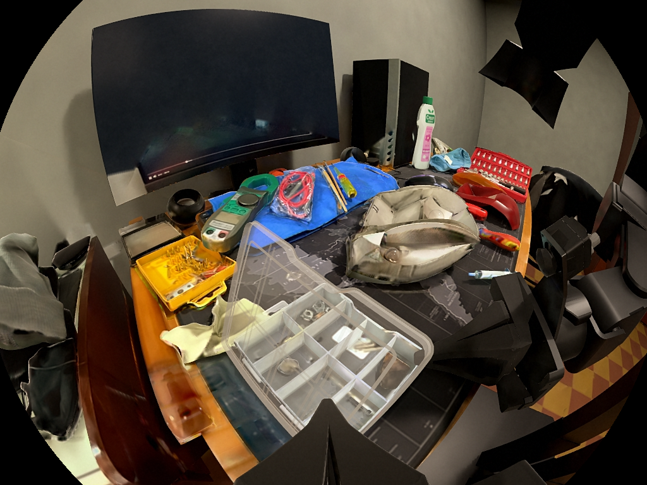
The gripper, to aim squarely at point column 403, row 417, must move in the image down.
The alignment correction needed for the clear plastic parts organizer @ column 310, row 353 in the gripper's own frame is 1cm left and 3cm up.
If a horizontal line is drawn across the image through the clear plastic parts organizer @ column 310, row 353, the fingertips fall below it.
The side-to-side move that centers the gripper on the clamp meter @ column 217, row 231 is 14cm left.
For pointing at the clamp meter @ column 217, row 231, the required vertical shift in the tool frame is up.
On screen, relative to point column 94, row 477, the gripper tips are higher.
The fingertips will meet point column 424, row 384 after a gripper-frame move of 9cm right, 4cm down and 7cm forward.
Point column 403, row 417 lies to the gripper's right.
